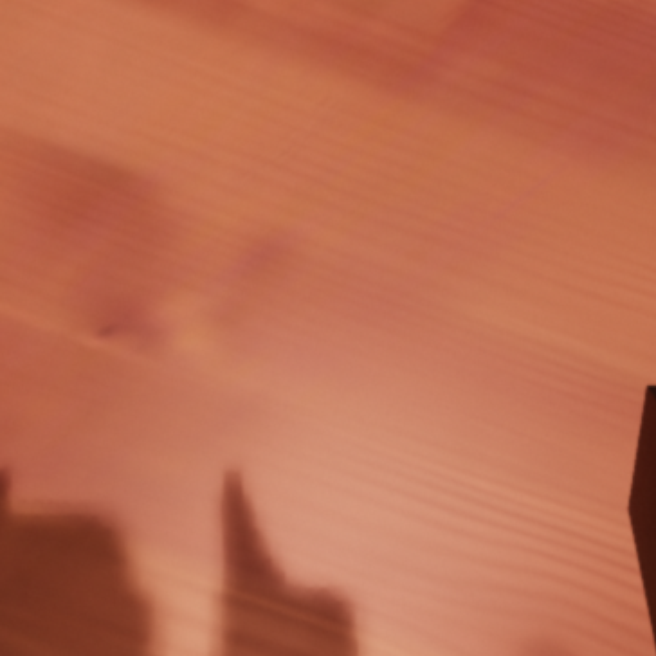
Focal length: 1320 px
Tell me if point <209, 640> is beyond 20 centimeters from the camera.
A. No B. Yes
B.
What's the depth of point <545, 572> in this frame?
A. 20.0 centimeters B. 35.2 centimeters C. 61.9 centimeters D. 11.4 centimeters
B.
What's the camera depth reading for point <20, 608>?
A. 34.0 centimeters B. 59.1 centimeters
A.
Say the depth of point <154, 557>.
A. 51.9 centimeters B. 34.5 centimeters
B.
